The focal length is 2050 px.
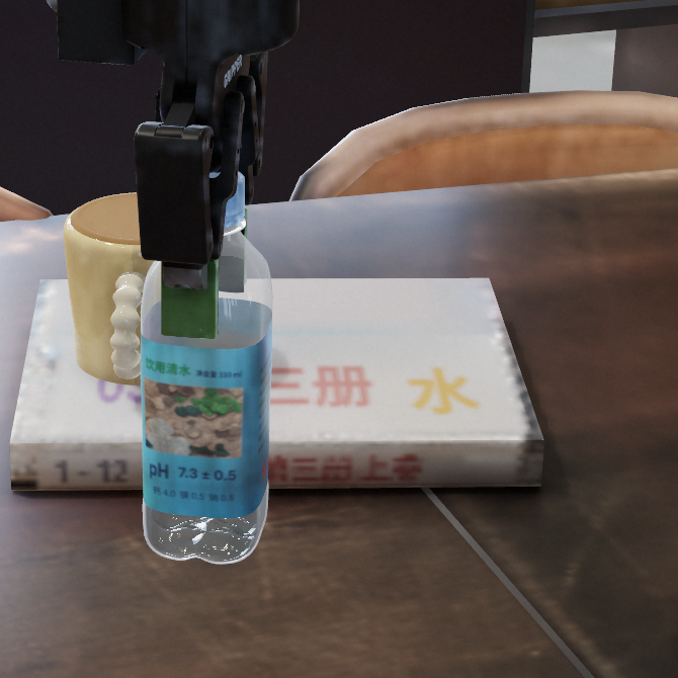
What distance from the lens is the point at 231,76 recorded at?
83.6 cm

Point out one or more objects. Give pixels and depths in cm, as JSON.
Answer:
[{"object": "clear water bottle", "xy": [200, 423], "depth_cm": 87.4}]

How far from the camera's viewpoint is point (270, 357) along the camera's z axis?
35.22 inches

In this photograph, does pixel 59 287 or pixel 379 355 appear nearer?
pixel 379 355

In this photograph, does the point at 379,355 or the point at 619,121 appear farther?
the point at 619,121

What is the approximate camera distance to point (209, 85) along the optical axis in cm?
80.4

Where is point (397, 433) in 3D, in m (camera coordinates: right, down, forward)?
(0.032, 0.053, 1.139)

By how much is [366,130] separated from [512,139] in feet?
0.450

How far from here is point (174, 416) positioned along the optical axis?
34.43 inches

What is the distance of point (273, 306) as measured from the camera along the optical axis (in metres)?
1.298

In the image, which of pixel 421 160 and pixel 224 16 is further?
pixel 421 160

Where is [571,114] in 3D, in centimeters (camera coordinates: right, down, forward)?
(19.1, -18.5, 169.2)

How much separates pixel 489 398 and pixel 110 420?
0.717 feet

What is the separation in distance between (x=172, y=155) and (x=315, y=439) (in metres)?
0.372

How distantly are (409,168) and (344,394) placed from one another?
1.641 feet

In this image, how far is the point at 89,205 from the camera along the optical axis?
47.25 inches

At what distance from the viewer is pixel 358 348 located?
1242mm

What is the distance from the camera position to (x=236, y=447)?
0.879 meters
